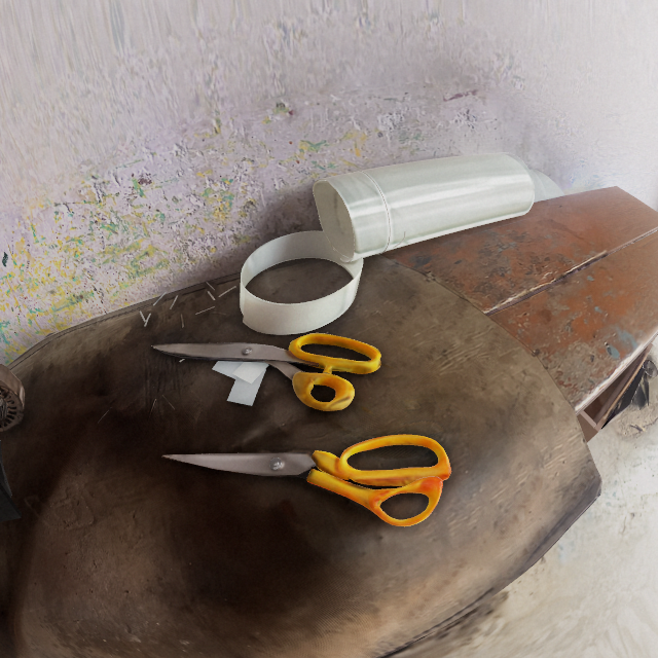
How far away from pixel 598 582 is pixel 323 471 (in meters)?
0.756

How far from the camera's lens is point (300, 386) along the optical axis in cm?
29.8

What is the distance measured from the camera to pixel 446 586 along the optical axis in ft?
0.665

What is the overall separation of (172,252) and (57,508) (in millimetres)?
349

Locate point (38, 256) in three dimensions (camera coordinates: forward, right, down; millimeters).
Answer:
(329, -392, -98)

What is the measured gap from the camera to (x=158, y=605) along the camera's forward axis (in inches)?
6.94

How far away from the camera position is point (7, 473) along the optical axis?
249mm

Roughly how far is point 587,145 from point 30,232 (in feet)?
3.544

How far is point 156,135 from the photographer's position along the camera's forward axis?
1.019 ft

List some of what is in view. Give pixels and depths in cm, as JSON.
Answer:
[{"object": "yellow scissors", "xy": [332, 469], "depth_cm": 24.3}, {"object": "white roll", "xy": [413, 211], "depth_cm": 37.6}]

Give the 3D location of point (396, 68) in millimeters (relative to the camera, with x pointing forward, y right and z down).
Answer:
(349, 90, -347)

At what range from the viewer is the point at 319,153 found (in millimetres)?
404

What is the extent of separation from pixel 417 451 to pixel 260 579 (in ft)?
0.524

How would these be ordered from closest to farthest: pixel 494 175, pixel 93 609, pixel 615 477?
pixel 93 609 < pixel 494 175 < pixel 615 477

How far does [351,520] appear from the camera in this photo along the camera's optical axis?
0.224 m

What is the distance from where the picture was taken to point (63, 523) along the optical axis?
21.7cm

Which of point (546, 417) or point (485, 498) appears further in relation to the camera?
point (546, 417)
